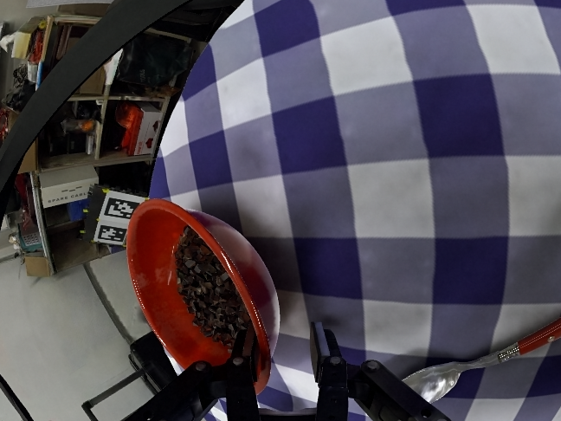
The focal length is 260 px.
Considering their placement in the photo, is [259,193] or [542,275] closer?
[542,275]

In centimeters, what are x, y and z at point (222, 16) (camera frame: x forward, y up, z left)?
(101.9, 98.1, 29.4)

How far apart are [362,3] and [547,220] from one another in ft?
0.504

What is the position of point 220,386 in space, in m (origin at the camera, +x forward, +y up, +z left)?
(0.102, -0.086, 0.030)

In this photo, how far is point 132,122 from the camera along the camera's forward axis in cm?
117.0

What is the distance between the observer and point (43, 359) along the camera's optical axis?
2.446 feet

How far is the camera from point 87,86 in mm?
830

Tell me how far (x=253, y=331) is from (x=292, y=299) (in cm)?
4.6

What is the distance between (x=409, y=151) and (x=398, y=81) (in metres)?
0.037

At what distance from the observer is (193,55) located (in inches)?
46.01

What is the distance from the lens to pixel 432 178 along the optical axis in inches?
4.45

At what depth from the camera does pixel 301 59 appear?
5.42 inches

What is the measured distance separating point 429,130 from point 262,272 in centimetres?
12.3

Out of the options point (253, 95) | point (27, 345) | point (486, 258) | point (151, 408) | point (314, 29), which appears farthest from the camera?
point (27, 345)

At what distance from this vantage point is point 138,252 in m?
0.204

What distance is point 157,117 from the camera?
1.250 m

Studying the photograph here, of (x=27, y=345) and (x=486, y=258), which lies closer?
(x=486, y=258)
